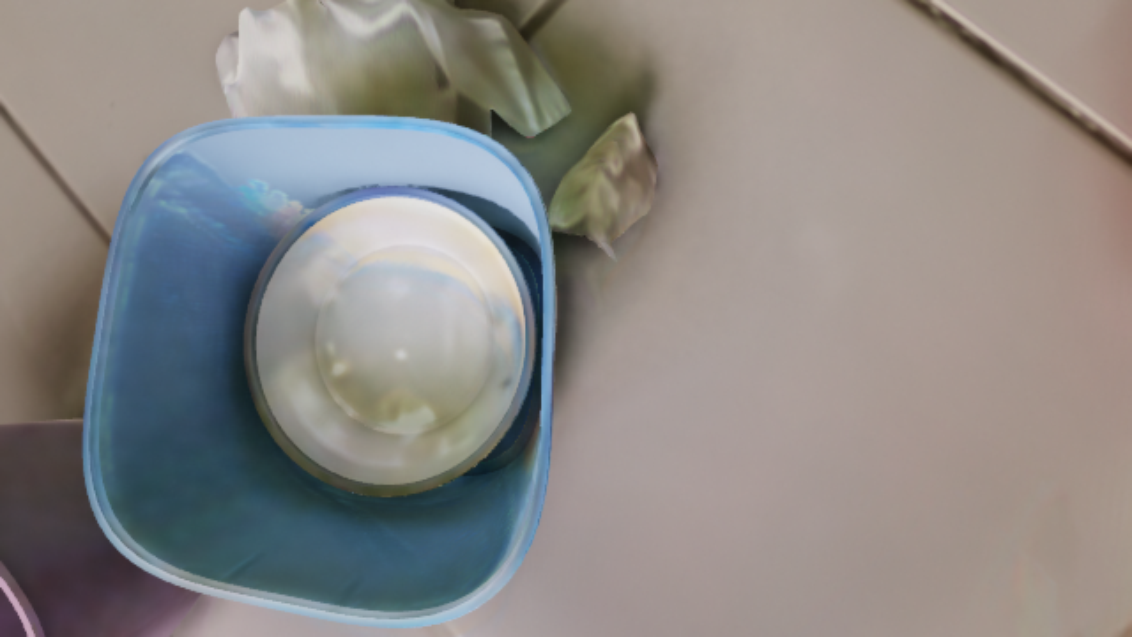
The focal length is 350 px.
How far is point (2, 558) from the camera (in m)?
0.105
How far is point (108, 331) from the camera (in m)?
0.096
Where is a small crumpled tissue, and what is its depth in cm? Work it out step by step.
Location: (607, 179)
Opposite edges: (579, 235), (642, 136)
Apparent size = sqrt((642 - 579)^2 + (235 - 136)^2) = 117 px
Real size: about 4.3 cm
Distance from the camera = focal length * real size / apparent size = 350 * 4.3 / 117 = 12.9 cm
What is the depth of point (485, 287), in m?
0.126
